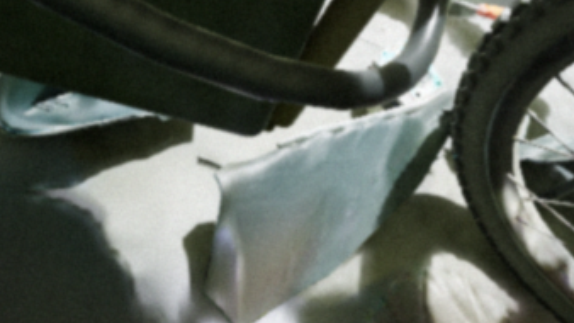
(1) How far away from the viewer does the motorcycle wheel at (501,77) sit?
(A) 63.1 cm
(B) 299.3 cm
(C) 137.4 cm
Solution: (A) 63.1 cm
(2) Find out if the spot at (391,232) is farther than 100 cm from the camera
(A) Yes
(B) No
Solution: (B) No
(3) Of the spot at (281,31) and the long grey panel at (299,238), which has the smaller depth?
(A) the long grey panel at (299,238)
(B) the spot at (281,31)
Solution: (B) the spot at (281,31)
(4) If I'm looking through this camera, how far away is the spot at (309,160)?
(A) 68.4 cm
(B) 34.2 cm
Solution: (A) 68.4 cm
